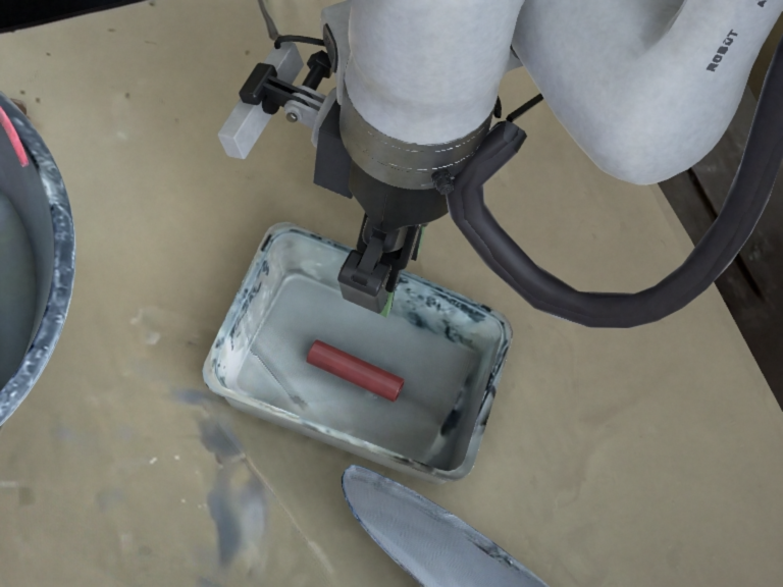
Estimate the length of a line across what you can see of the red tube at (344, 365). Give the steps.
Actual size ~ 6.7 cm
Edge pixels: (310, 350), (400, 391)
Apparent size = sqrt((400 - 310)**2 + (391 - 350)**2) = 99 px
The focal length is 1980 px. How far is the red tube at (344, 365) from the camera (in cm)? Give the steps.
Depth = focal length * actual size / apparent size = 1980 * 6.7 / 99 = 134.0 cm
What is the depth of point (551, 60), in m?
1.06
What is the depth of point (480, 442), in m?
1.28
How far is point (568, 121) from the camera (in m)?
1.07
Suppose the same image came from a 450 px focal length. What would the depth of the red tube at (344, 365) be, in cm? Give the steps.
Depth = focal length * actual size / apparent size = 450 * 6.7 / 99 = 30.5 cm
